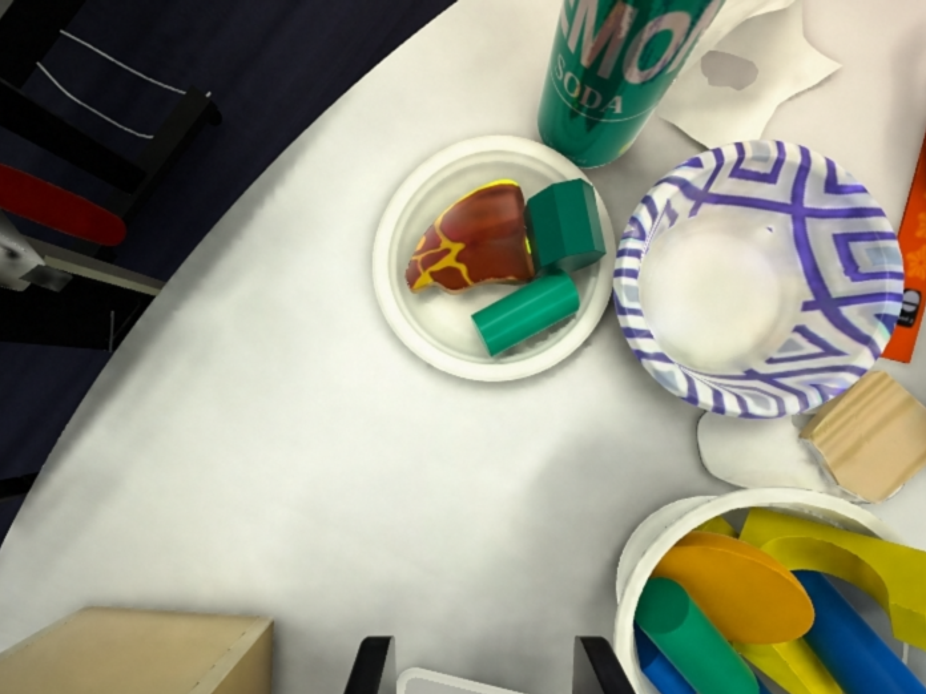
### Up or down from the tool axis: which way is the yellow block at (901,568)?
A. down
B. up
A

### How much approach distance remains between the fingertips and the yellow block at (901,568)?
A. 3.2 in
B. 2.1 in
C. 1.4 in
B

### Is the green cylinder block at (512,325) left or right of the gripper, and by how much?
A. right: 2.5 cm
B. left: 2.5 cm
A

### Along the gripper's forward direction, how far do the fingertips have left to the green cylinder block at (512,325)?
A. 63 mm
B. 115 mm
B

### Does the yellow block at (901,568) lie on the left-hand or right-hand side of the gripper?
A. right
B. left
A

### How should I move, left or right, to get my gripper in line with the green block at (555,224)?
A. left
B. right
B

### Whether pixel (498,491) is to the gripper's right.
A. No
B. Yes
B

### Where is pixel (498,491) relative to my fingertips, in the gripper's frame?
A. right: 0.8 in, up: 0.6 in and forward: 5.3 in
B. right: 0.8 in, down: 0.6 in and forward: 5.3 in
B

